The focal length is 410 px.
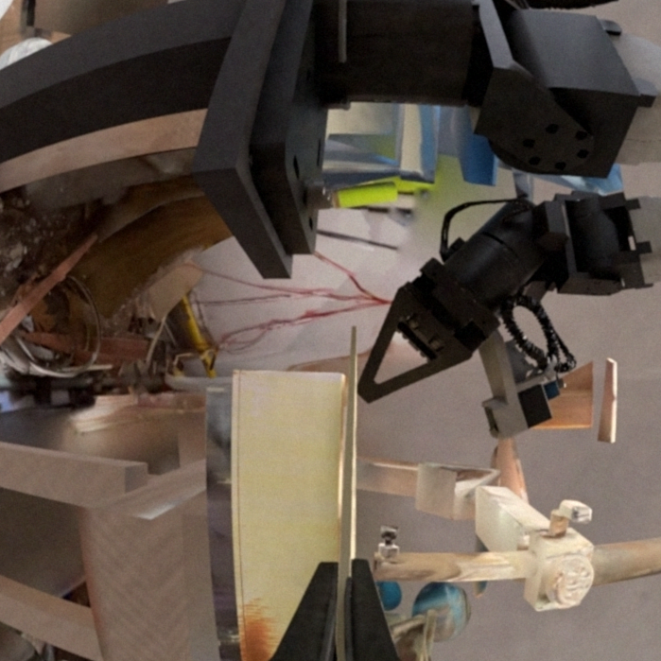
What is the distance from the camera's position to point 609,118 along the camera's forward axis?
0.14 metres

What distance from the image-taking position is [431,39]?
5.05 inches

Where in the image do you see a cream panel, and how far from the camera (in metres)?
[347, 490], 0.102 metres

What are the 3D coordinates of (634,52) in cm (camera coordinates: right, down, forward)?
(13.7, -14.0, 12.9)

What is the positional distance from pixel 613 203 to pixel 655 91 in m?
0.17

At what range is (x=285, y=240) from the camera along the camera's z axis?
0.482ft

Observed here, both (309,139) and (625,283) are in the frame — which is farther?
(625,283)

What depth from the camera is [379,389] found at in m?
0.28

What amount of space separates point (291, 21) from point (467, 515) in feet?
1.87

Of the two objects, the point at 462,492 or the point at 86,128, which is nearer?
the point at 86,128

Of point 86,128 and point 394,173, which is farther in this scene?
point 394,173

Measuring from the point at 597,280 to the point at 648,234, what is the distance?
0.06 meters

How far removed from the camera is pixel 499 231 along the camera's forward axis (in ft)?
0.96

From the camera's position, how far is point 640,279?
271mm

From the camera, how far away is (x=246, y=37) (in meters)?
0.11

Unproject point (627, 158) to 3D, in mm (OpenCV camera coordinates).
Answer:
(144, -92, 158)

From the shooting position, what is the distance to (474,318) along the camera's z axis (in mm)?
256
